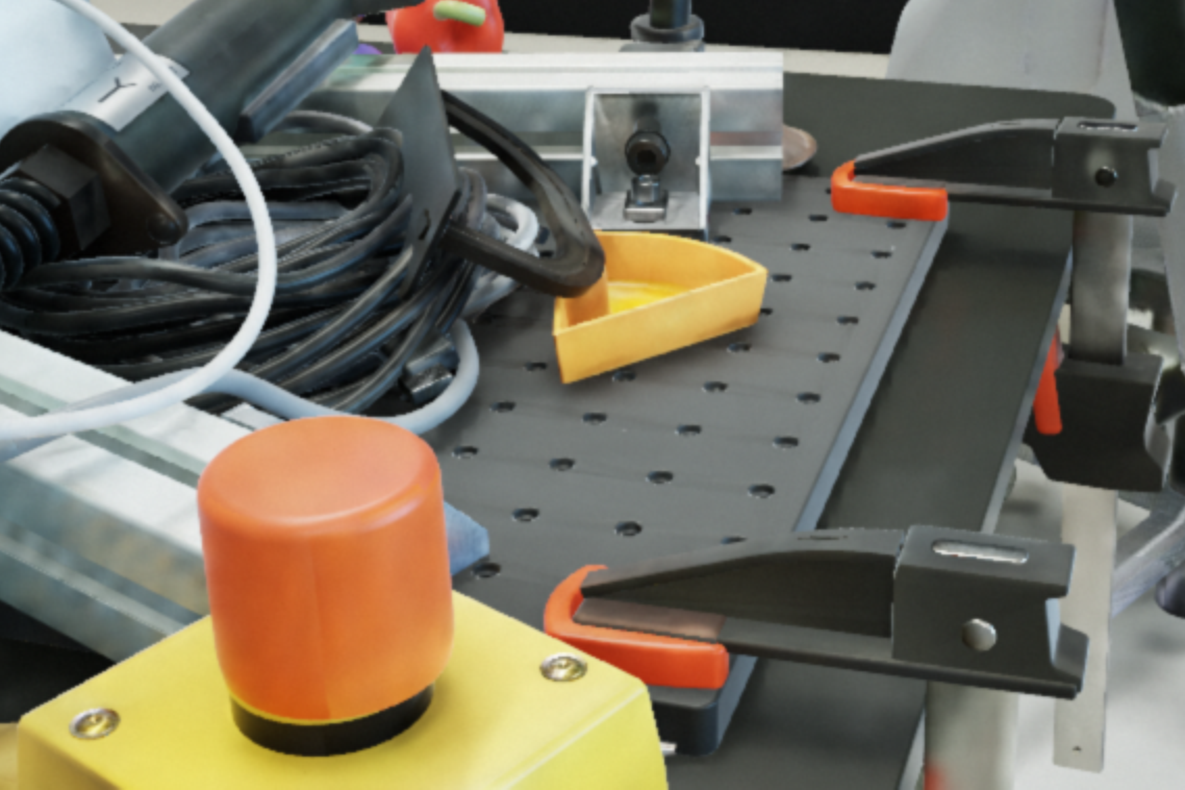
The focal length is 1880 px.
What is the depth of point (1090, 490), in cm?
63.6
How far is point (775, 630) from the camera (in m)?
0.377
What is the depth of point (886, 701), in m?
0.394
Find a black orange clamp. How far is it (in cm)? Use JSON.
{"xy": [821, 599], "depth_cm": 37.4}
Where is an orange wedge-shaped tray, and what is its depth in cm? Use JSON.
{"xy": [642, 274], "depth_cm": 55.4}
